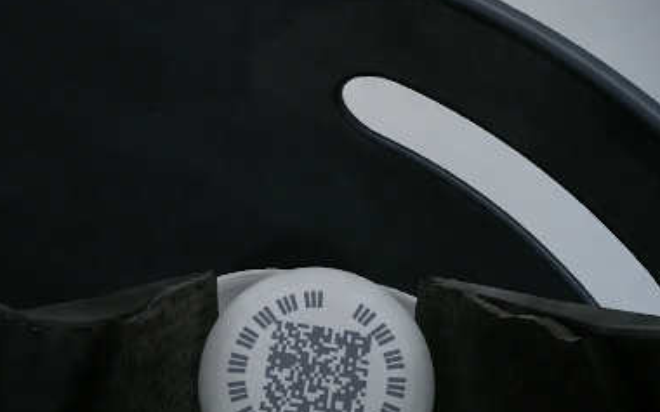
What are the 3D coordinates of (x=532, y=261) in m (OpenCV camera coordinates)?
(0.035, 0.010, 0.129)

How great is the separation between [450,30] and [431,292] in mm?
36

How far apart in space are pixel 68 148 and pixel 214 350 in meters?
0.074

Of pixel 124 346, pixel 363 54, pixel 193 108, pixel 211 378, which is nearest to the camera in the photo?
pixel 124 346

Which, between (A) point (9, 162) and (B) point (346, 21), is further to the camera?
(A) point (9, 162)

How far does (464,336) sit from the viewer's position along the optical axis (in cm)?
8.3

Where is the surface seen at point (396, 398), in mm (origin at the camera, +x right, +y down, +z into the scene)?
(8, 24, 89)

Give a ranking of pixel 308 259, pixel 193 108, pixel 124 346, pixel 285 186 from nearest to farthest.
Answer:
pixel 124 346
pixel 193 108
pixel 285 186
pixel 308 259

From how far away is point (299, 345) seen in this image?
0.300 feet

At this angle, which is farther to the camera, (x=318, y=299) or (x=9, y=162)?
(x=9, y=162)

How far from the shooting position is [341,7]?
106 mm

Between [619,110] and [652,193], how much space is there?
13 mm

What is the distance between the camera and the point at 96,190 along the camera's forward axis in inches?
6.44

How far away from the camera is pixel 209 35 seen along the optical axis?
119 millimetres

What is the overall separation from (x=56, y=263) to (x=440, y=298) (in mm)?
127

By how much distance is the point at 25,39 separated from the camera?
0.117m

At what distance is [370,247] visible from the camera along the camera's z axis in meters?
0.170

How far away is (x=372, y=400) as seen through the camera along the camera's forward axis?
3.50 inches

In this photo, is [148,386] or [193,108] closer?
[148,386]

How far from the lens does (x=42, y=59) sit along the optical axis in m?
0.122

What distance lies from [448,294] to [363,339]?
1.2 centimetres

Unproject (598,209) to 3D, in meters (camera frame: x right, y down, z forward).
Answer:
(0.038, 0.001, 0.107)
